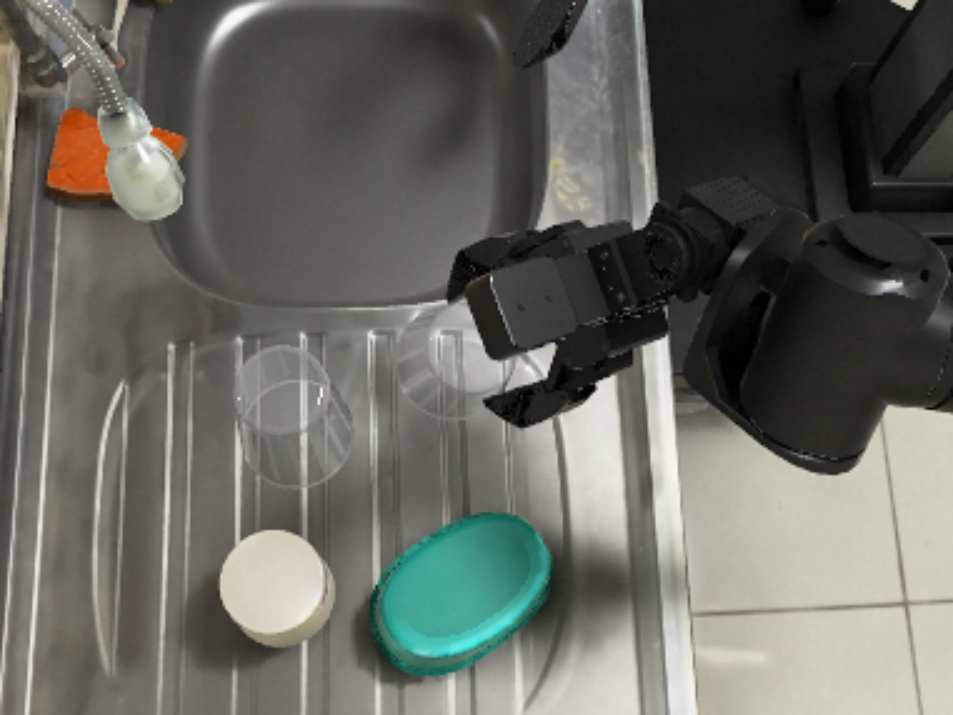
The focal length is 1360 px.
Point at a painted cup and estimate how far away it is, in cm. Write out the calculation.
Location: (253, 593)
Opposite edges: (236, 622), (317, 554)
Apparent span = √((317 − 236)² + (622 − 554)²) = 106 px
Real span ≈ 7.1 cm
Depth = focal length × real span ÷ apparent span = 1360 × 7.1 ÷ 106 = 91.1 cm
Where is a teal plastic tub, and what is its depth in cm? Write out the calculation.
Location: (443, 608)
Opposite edges: (380, 647), (542, 538)
Apparent span = √((542 − 380)² + (647 − 538)²) = 195 px
Real span ≈ 14.7 cm
Depth = focal length × real span ÷ apparent span = 1360 × 14.7 ÷ 195 = 102.5 cm
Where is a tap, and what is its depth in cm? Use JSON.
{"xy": [148, 193], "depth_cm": 74.1}
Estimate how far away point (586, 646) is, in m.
1.04
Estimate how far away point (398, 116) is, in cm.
127.9
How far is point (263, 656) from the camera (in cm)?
101.5
